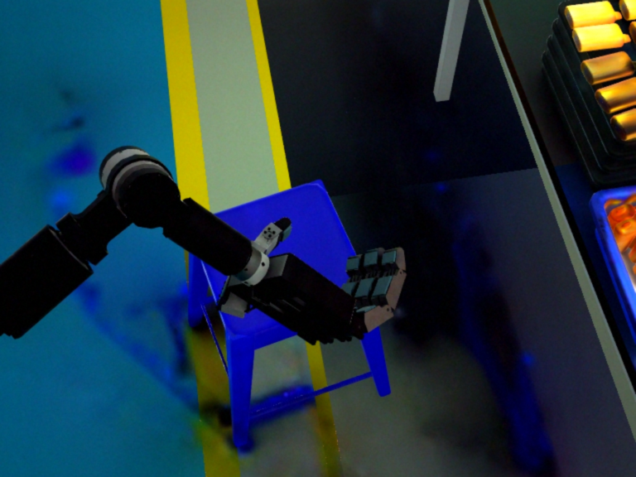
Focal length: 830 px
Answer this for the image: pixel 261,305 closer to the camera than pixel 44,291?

No.

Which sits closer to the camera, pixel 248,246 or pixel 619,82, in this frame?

pixel 248,246

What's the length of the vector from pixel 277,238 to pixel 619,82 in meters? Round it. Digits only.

0.59

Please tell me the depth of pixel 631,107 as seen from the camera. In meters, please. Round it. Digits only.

1.27

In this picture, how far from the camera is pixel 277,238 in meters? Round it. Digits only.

1.10

